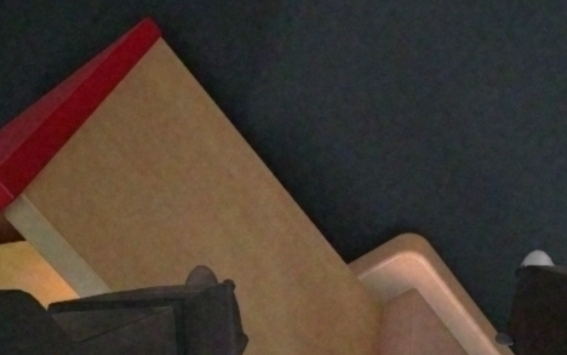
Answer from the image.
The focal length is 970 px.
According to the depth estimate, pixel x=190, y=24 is twenty-five centimetres from the camera.
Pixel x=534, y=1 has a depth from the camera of twenty-three centimetres.
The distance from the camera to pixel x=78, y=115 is nineteen centimetres.
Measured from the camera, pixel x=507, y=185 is twenty-six centimetres away.
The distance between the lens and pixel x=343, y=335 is twenty-three centimetres.
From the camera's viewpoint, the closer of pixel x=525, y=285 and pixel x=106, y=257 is pixel x=525, y=285.
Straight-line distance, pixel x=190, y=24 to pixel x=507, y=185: nine centimetres.
